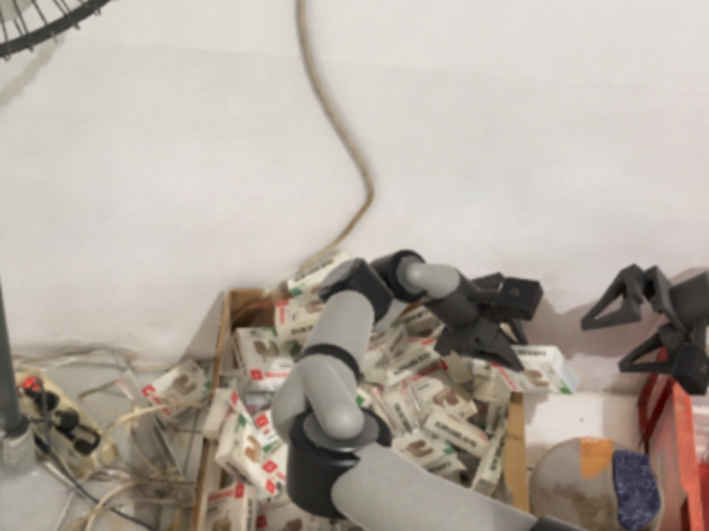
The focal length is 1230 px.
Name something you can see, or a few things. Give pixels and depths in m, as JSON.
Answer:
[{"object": "small white box", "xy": [542, 378], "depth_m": 1.410}]

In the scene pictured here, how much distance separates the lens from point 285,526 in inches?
58.38

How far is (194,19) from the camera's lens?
134.5 cm

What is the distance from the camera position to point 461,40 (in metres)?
1.338

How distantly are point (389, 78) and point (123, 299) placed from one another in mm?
568

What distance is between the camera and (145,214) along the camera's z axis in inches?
62.97

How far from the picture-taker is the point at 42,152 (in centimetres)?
152.4

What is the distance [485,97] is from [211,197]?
0.385 m

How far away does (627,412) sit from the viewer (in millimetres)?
1829

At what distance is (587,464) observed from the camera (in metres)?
1.558

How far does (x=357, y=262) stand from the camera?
128.8 cm

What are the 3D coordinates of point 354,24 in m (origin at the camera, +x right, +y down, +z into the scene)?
(0.000, -0.261, 1.333)

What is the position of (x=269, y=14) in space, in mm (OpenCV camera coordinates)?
(-91, -271, 1331)

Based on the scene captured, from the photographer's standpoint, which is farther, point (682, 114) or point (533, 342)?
point (533, 342)

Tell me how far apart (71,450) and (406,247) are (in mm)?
533

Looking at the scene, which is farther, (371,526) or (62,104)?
(62,104)

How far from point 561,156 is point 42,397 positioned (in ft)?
2.538

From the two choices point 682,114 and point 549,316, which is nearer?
point 682,114
